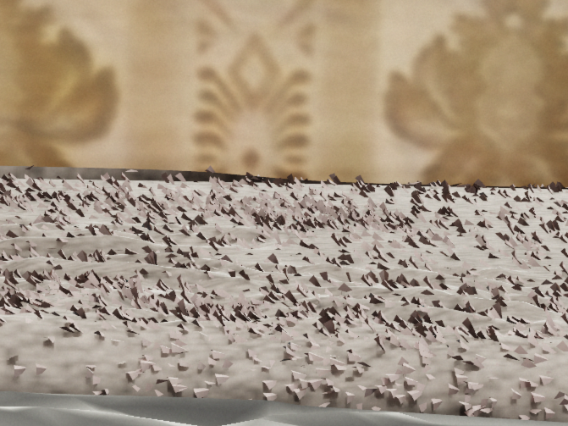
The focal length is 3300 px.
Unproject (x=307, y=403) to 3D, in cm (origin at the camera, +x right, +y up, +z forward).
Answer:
(0.3, -2.7, 47.2)

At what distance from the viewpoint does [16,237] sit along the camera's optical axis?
562 mm

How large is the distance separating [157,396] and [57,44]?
0.41 meters

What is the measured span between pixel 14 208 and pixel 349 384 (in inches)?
6.03

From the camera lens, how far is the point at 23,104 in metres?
0.87

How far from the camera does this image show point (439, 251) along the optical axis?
57.9cm

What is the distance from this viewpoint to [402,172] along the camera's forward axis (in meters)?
0.89

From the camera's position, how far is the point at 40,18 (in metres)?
0.87

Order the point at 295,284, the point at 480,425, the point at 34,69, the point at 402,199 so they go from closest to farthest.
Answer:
1. the point at 480,425
2. the point at 295,284
3. the point at 402,199
4. the point at 34,69

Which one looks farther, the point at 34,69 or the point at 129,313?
the point at 34,69

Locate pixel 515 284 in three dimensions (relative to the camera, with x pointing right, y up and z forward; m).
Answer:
(0.038, -0.012, 0.545)

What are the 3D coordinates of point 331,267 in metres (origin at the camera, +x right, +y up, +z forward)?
(0.008, -0.009, 0.547)

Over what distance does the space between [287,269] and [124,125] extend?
0.34m

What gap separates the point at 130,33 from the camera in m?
0.88

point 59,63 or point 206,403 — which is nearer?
point 206,403

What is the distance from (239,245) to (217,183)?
89 mm

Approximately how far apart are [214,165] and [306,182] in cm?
21.2

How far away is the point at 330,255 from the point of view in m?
0.57

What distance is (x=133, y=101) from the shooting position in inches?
34.58

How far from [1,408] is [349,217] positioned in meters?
0.17

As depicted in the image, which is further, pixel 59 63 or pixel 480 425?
pixel 59 63

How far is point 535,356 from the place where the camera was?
0.48 metres

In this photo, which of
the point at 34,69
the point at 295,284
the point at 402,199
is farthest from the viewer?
the point at 34,69
